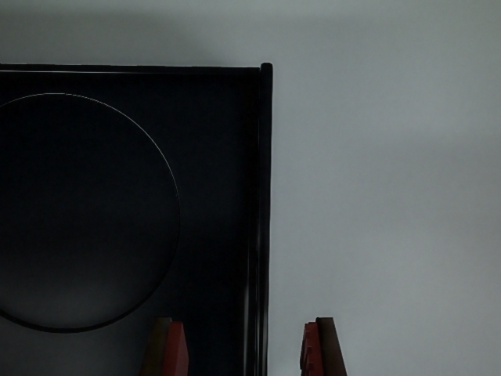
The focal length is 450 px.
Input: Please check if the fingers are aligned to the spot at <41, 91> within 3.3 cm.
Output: Nope
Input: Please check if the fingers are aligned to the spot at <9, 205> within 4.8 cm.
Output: Nope
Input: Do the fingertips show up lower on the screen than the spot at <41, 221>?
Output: Yep.
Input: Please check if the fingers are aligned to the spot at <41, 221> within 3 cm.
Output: Nope
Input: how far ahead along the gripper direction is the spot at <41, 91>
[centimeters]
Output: It's 7.0 cm.
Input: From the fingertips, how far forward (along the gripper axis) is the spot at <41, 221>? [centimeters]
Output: Around 4.6 cm forward.
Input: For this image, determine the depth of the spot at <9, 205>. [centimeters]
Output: Maybe 15.3 cm.
